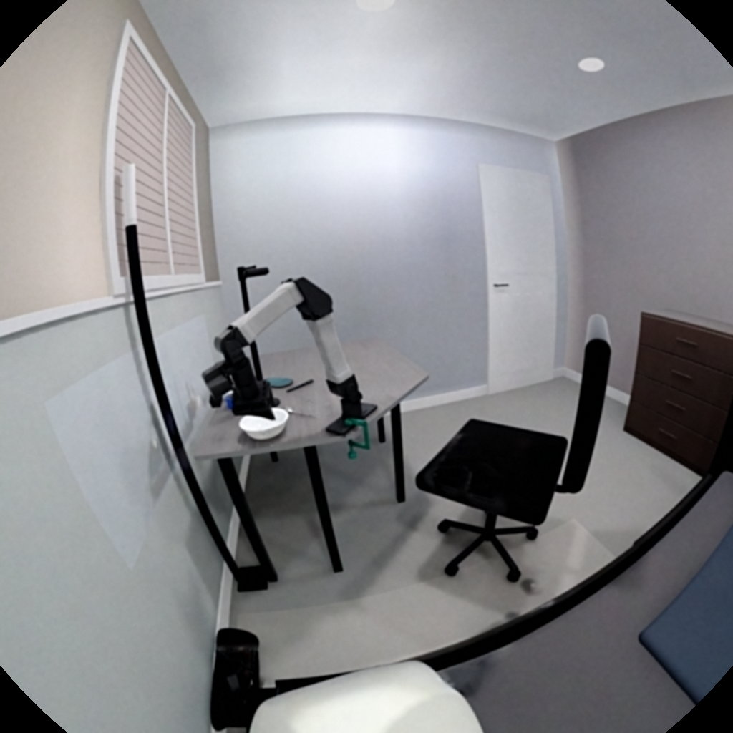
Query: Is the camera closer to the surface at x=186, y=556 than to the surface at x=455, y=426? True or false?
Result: True.
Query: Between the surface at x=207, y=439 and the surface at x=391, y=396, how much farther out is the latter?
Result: 21.7 cm.
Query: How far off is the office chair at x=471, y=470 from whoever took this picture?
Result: 103.6 cm.
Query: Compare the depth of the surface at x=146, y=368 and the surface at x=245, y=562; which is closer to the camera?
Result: The surface at x=146, y=368.
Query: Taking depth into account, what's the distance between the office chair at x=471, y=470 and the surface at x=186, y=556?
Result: 102.0 cm.
